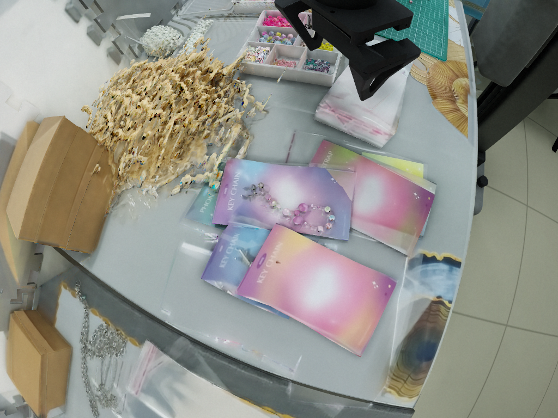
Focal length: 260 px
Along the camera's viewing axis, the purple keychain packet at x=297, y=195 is 11.3 inches out.
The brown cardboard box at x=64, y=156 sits 8.8 inches from the camera.
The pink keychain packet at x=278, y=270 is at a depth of 10.3 inches.
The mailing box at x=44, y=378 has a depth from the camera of 8.6 inches.
